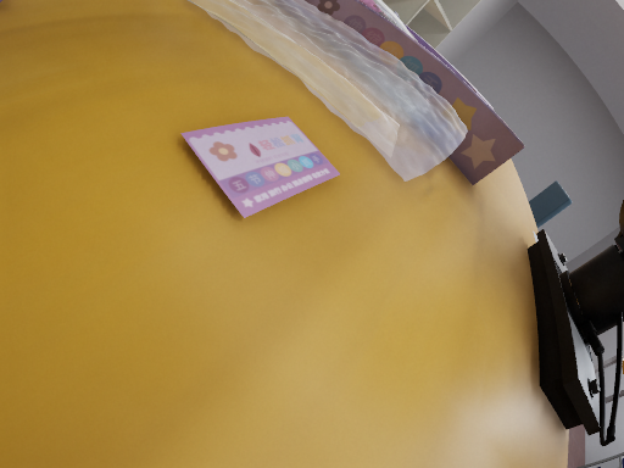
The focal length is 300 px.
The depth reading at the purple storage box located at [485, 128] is twenty-two centimetres.
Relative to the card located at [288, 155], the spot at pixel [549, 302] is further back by eight centimetres.
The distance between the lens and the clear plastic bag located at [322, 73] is fifteen centimetres.
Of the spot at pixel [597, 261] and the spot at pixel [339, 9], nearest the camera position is the spot at pixel [597, 261].
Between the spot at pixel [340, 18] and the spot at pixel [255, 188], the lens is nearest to the spot at pixel [255, 188].
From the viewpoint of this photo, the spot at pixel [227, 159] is nine centimetres away.
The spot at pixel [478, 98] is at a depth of twenty-one centimetres.
